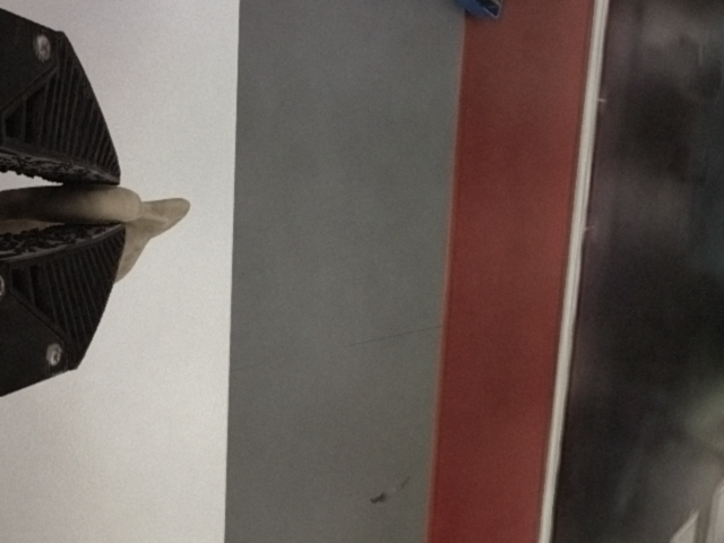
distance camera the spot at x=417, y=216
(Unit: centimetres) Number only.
206.4
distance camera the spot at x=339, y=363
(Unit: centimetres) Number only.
190.0
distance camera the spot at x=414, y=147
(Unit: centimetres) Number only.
200.5
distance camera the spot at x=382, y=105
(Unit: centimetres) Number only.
187.8
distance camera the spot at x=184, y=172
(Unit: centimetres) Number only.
51.3
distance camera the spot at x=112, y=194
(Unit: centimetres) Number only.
18.7
